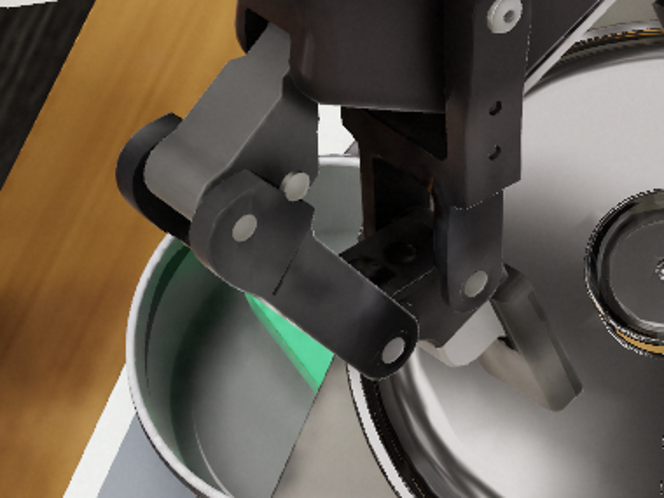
> How far apart, point to point, are the surface at (416, 282) and the surface at (303, 362)?
A) 44 cm
B) 95 cm
A
> From the camera's point of view, is the surface at (469, 165) more than 80 cm away?
A) Yes
B) No
B
> Okay, the surface at (210, 159) versus the surface at (51, 67): which one's closer to the camera?
A) the surface at (210, 159)
B) the surface at (51, 67)
A
> distance camera the surface at (121, 138)
A) 74 cm
B) 154 cm
B
> i need the depth for the surface at (416, 282)
A) 21 cm
B) 43 cm
C) 30 cm
B
